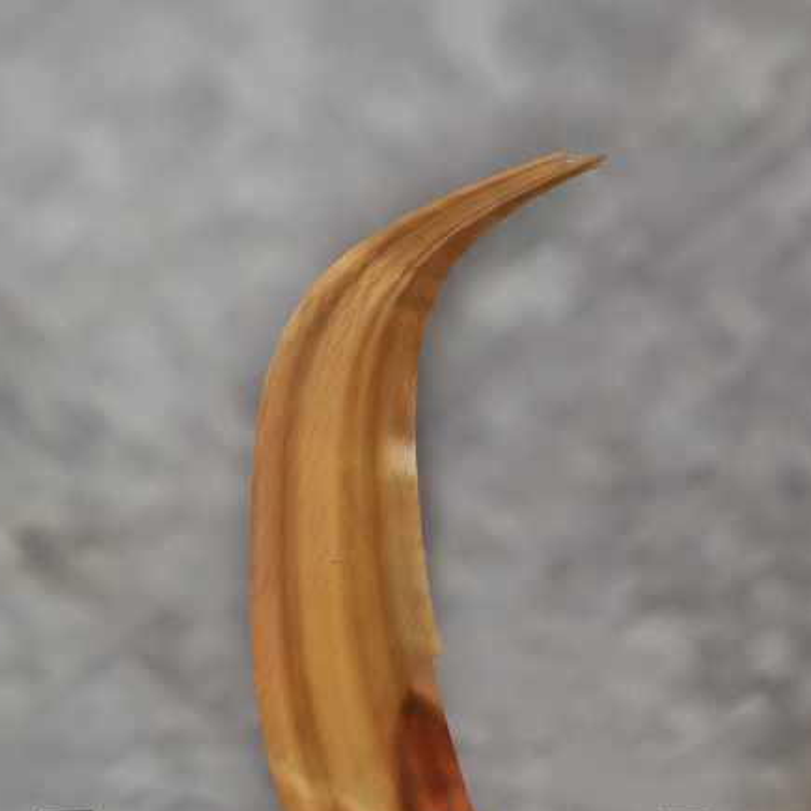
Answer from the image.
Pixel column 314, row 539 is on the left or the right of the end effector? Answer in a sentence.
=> Relative to my fingers, pixel column 314, row 539 is on my left.
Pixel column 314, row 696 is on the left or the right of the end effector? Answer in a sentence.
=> Relative to my fingers, pixel column 314, row 696 is on my left.
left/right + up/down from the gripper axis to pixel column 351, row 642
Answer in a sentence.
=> For the TCP to aim directly at pixel column 351, row 642, the required in-plane correction is 5 millimeters left and 9 millimeters up.
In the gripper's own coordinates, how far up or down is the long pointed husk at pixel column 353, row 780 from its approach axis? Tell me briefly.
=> Move 25 millimeters down.
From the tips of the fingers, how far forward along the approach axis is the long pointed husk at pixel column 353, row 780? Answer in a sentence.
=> Moving straight along its axis, the tool tip reaches the level of the long pointed husk at pixel column 353, row 780 after 22 millimeters.
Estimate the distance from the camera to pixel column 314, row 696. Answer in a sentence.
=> The picture puts pixel column 314, row 696 at a depth of 122 millimeters.
